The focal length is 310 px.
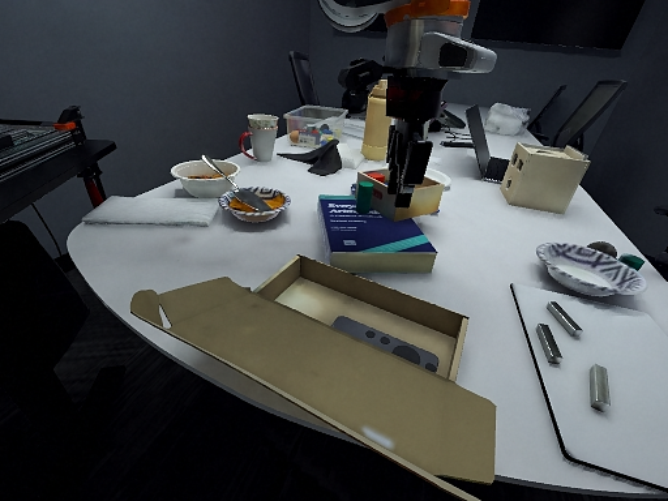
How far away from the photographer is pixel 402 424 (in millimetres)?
233

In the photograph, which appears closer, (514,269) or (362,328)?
(362,328)

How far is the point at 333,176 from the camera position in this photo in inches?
36.65

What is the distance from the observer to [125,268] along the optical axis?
1.578 ft

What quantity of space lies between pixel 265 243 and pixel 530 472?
481 millimetres

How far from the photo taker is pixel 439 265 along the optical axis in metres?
0.562

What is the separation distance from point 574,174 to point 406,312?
26.33 inches

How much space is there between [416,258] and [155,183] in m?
2.015

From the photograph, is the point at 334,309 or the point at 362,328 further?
the point at 334,309

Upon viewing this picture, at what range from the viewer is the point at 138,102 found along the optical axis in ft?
5.734

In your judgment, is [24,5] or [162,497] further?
[24,5]

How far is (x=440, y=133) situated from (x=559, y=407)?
1.621 m

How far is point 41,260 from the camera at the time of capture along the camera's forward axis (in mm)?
691

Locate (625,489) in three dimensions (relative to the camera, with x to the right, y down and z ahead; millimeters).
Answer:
(263, 216, 275)

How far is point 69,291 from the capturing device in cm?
77.8

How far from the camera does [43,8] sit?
126.5cm

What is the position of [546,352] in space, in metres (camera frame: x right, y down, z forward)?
(0.271, 0.131, 0.390)
